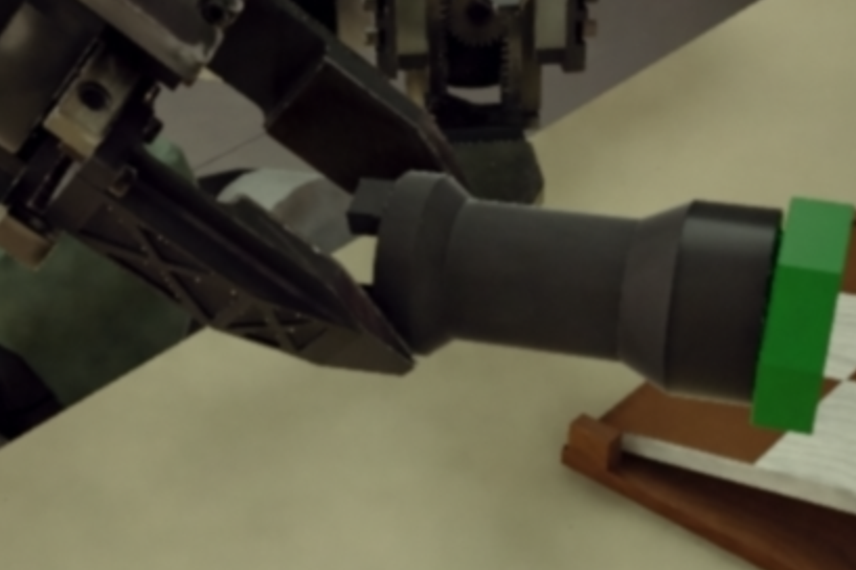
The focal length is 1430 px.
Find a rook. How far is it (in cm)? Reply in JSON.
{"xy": [616, 275], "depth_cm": 28.0}
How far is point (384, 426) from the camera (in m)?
0.427
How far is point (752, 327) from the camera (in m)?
0.268
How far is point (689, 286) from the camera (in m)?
0.271
